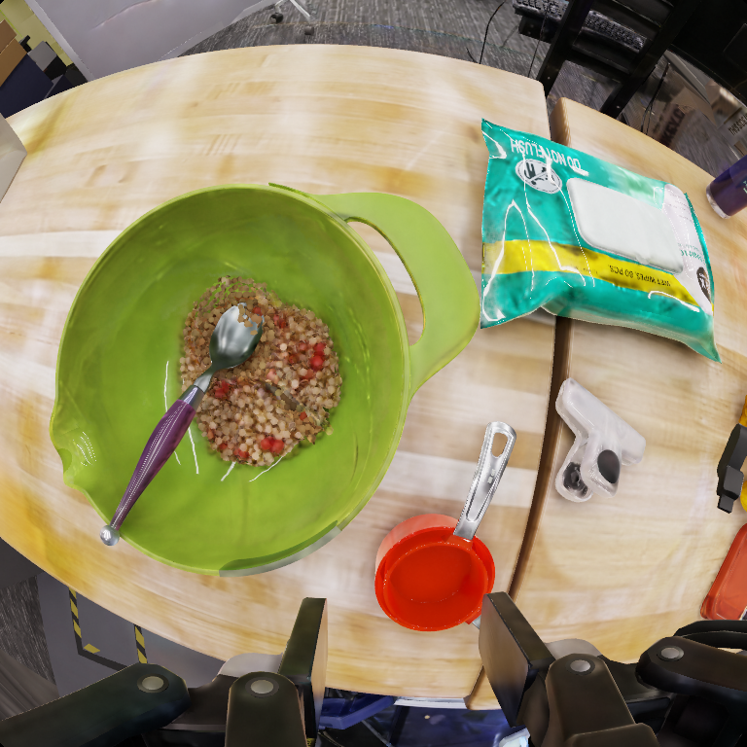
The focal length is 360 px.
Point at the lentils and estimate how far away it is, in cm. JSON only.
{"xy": [292, 359], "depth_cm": 22.0}
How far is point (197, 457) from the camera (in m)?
0.211
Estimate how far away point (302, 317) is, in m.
0.224
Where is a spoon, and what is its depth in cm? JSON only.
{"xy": [227, 338], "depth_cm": 22.0}
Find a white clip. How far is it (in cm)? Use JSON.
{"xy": [602, 430], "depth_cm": 20.5}
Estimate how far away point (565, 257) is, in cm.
19.7
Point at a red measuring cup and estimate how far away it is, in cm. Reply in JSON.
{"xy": [429, 599], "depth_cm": 21.1}
